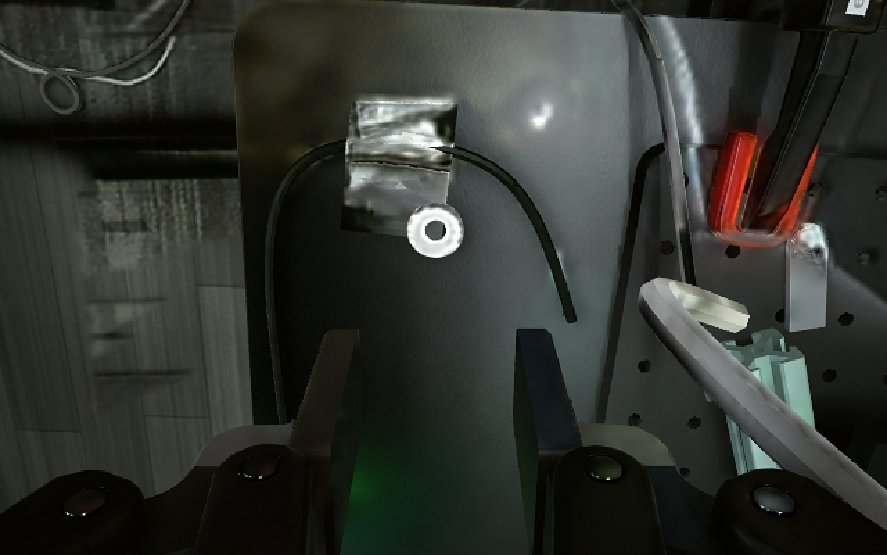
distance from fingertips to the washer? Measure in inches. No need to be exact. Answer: About 5 inches
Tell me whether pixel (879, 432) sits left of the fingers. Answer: No
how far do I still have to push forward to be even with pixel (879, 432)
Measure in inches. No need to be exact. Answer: About 4 inches
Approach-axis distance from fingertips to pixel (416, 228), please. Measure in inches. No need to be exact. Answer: About 5 inches
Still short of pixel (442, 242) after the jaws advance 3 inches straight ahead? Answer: Yes
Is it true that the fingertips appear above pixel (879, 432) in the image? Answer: Yes
